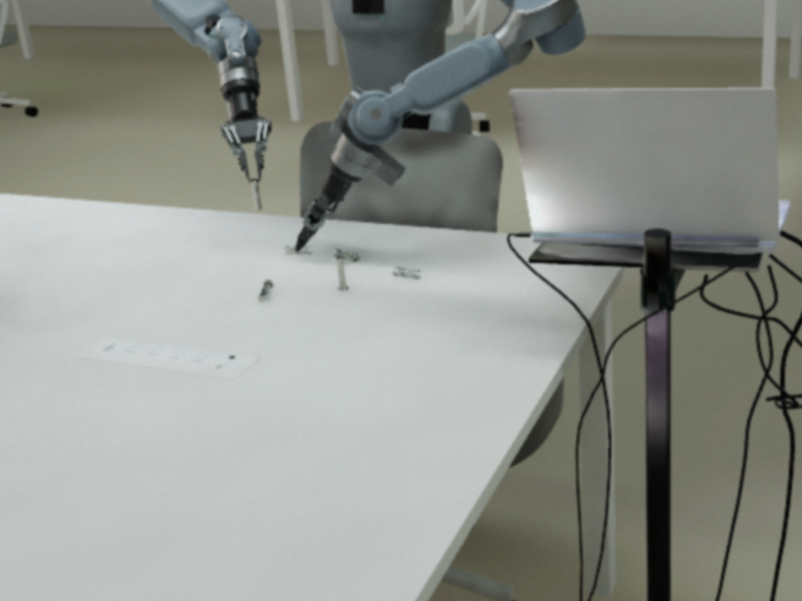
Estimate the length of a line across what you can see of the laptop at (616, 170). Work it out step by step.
Real size ~ 36.3 cm
Opposite edges: (522, 170), (778, 170)
Apparent size = 778 - 522 = 256 px
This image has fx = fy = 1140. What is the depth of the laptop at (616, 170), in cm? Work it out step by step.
Distance from the camera = focal length * real size / apparent size = 1140 * 36.3 / 256 = 161.6 cm
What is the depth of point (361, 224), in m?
2.25
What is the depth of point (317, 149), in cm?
230.2
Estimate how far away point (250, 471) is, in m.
1.45
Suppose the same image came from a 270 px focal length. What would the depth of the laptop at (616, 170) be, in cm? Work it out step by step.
Distance from the camera = focal length * real size / apparent size = 270 * 36.3 / 256 = 38.3 cm
